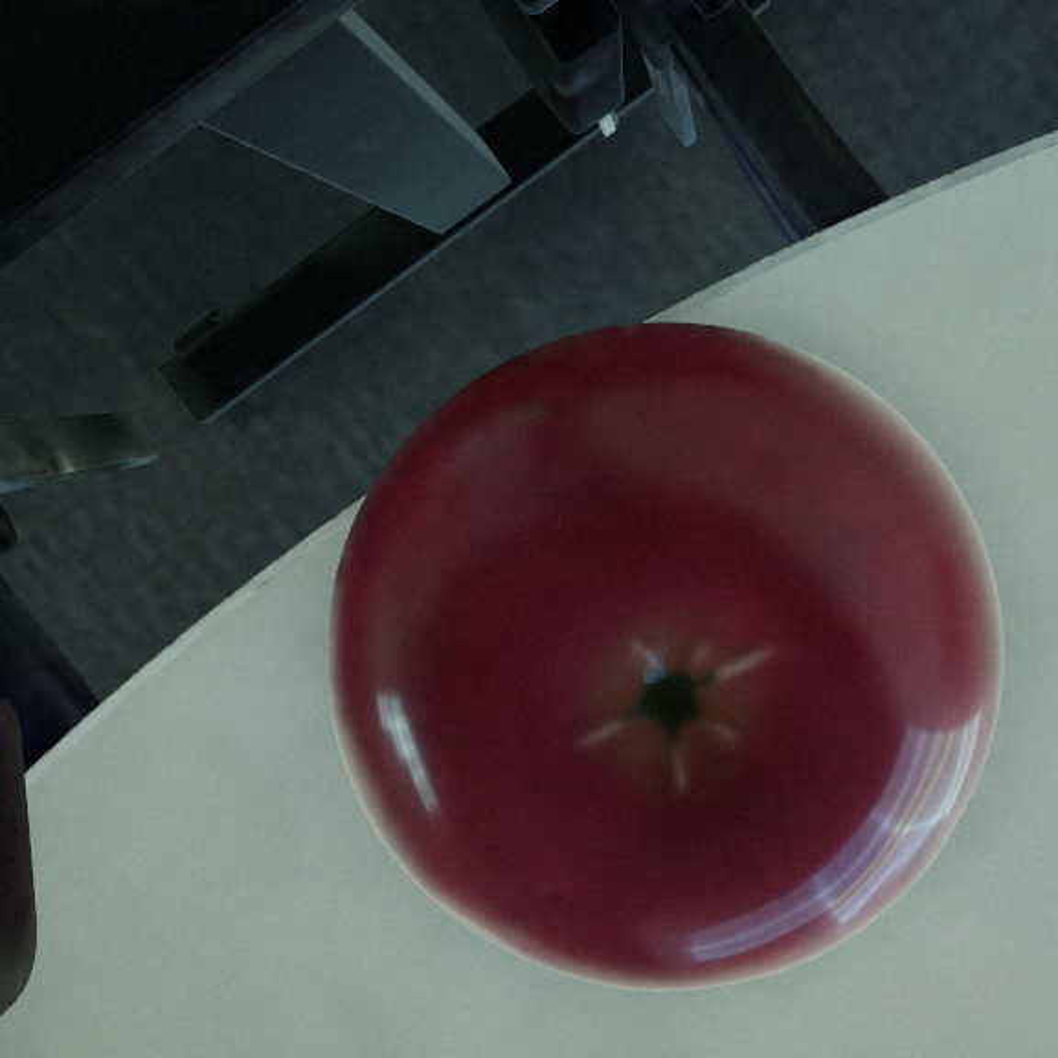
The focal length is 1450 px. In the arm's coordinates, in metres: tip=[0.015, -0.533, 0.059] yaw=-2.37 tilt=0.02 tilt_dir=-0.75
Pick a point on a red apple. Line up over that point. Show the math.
Red apple: at (731, 572)
Where the gripper would land: (629, 707)
Gap right in the picture ≈ 0.010 m
Gap up in the picture ≈ 0.014 m
Picture right, in the arm's axes = (cos(yaw), sin(yaw)) = (cos(-2.37), sin(-2.37)) = (-0.717, -0.697)
Picture up, in the arm's axes = (-sin(yaw), cos(yaw)) = (0.697, -0.717)
Move = gap right × picture right + gap up × picture up = 0.010 × (-0.717, -0.697) + 0.014 × (0.697, -0.717) = (0.003, -0.017) m
Goal = tip + move = (0.015, -0.533) + (0.003, -0.017) = (0.018, -0.550) m
Length of the move = √(0.003² + (-0.017)²) = 0.017 m
Already lined up (within 0.02 m)? 0.017 < 0.02, so yes
